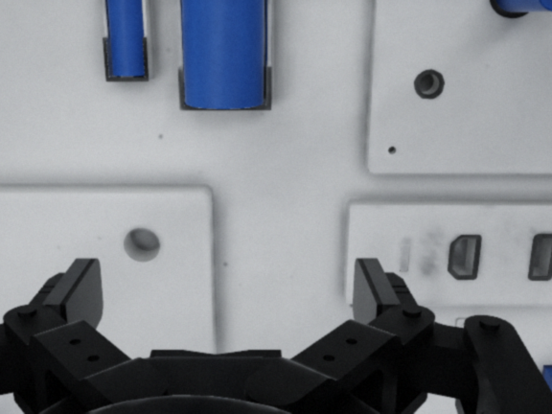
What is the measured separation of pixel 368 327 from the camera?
0.464 ft

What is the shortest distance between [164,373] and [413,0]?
0.617ft

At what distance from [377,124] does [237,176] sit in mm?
68

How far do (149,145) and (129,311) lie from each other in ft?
0.265

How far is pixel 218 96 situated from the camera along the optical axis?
0.237 metres

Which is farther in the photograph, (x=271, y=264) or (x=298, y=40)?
(x=271, y=264)

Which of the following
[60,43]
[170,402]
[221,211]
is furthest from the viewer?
[221,211]

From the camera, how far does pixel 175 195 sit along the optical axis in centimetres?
27.0

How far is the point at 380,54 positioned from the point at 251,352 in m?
0.159

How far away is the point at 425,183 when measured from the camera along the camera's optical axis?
0.284 m

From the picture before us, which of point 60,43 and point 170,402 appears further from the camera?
point 60,43

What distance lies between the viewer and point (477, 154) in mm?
271

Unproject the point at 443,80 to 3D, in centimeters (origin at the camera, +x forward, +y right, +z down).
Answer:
(26.0, 7.1, -5.4)

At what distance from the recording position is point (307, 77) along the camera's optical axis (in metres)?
0.268

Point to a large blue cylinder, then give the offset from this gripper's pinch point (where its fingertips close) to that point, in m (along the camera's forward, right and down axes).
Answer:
[207, 36], offset (0.022, -0.010, -0.090)

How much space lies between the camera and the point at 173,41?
0.263 metres

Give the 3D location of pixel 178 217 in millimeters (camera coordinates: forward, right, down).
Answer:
(273, -44, 5)

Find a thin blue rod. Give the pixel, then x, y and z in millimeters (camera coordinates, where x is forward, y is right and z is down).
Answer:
[130, 41], at (248, -60, -69)

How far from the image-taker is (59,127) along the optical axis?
0.898ft
